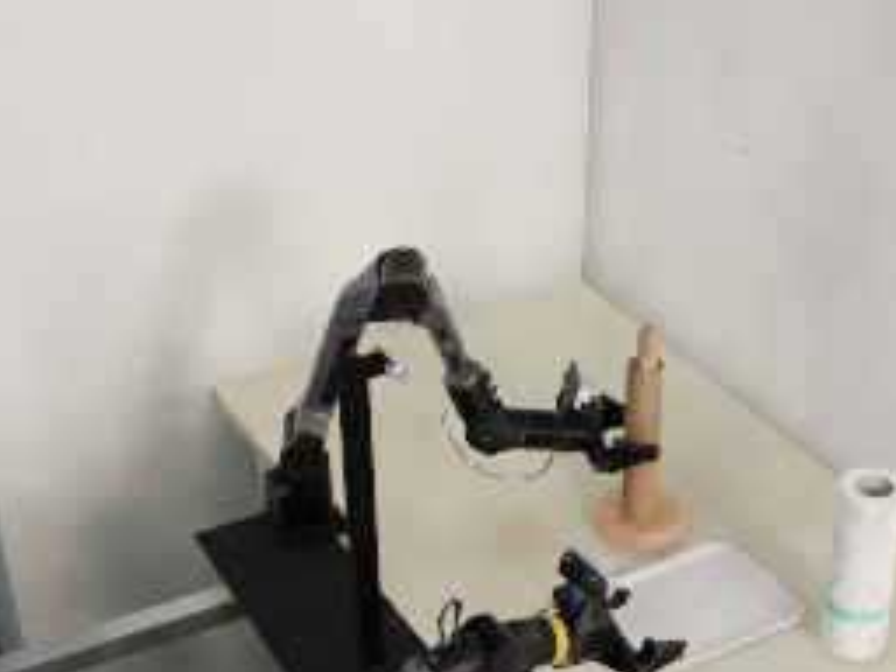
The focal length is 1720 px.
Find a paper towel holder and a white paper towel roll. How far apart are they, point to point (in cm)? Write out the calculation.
Paper towel holder: at (617, 530), depth ≈ 242.2 cm
White paper towel roll: at (862, 617), depth ≈ 216.1 cm
Gap across the image ≈ 28.4 cm
Depth gap = 242.2 − 216.1 = 26.1 cm
Total distance = √(gap across the image² + depth gap²) = √(28.4² + 26.1²) = 38.6 cm
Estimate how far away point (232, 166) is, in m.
2.66
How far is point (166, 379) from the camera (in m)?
2.82
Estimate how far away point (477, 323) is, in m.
2.97
